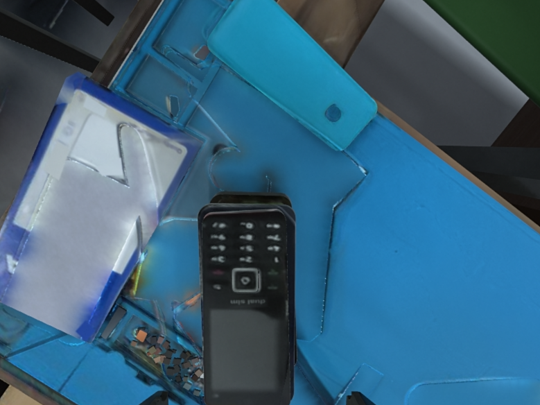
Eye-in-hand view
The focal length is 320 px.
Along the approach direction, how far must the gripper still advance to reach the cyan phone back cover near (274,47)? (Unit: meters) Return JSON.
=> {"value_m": 0.124}
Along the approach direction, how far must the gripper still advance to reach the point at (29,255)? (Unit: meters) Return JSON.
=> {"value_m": 0.118}
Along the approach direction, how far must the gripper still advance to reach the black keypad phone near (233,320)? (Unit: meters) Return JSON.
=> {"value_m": 0.068}
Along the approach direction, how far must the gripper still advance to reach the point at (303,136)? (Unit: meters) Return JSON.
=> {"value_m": 0.132}
